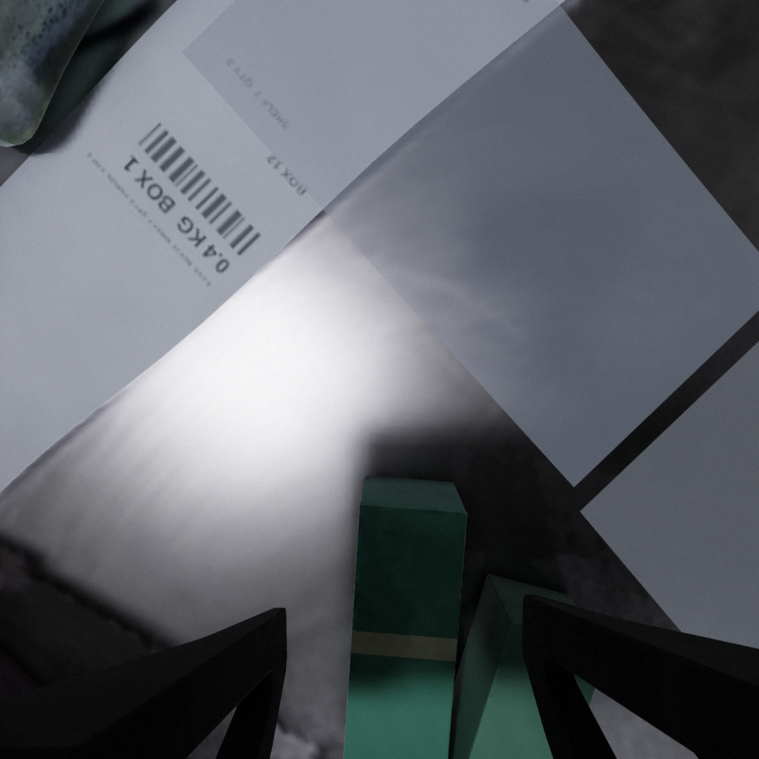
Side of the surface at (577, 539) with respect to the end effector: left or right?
right

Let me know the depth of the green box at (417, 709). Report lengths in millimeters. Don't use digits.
one hundred forty-one millimetres

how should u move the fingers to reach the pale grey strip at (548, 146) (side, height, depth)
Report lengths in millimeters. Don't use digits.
forty-eight millimetres to the right, one hundred twenty-eight millimetres up, fifty-two millimetres forward

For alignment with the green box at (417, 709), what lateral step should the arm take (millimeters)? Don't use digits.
five millimetres to the right

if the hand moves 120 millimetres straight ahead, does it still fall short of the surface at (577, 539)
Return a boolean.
false

